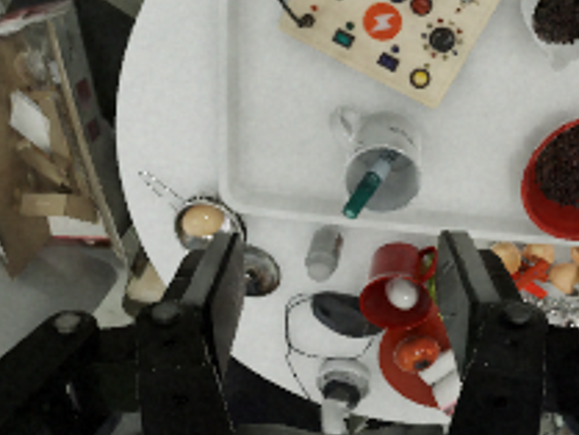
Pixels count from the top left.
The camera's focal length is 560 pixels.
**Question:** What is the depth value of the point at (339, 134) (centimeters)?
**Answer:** 56.5 centimeters

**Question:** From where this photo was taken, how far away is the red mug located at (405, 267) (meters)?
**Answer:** 0.674 meters

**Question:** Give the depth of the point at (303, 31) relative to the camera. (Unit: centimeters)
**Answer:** 56.6 centimeters

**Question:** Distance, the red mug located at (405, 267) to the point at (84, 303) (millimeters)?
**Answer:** 615 millimeters

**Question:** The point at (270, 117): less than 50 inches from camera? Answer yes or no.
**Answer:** yes

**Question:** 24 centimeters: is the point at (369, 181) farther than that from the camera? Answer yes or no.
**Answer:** yes

